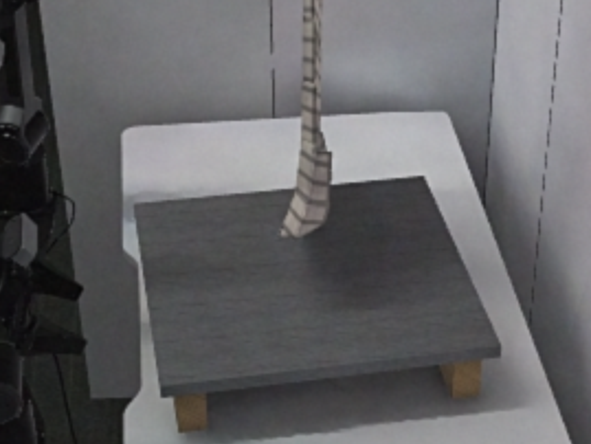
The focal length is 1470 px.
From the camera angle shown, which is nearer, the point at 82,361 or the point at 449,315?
the point at 449,315

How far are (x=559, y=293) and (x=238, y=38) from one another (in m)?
0.768

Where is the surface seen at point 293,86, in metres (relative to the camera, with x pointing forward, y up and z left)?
(2.716, 0.247, 0.003)

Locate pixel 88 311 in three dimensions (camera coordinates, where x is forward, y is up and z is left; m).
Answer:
(2.981, -0.180, 0.416)

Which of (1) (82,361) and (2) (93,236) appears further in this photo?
(1) (82,361)

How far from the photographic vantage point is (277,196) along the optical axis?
2.305 metres

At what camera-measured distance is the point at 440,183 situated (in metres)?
2.526

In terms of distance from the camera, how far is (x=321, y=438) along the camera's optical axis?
6.480ft

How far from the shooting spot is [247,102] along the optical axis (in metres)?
2.732

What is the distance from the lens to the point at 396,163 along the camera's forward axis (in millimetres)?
2584

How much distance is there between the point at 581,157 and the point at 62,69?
1017 millimetres

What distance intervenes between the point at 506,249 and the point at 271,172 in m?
0.462

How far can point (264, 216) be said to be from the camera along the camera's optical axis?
2257 millimetres

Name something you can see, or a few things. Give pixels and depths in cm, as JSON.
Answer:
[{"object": "board", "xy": [416, 311], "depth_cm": 204.6}]

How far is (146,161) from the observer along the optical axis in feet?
8.533

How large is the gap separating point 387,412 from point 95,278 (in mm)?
1069

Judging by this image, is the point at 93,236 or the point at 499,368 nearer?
the point at 499,368

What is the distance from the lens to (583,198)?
214.2 cm
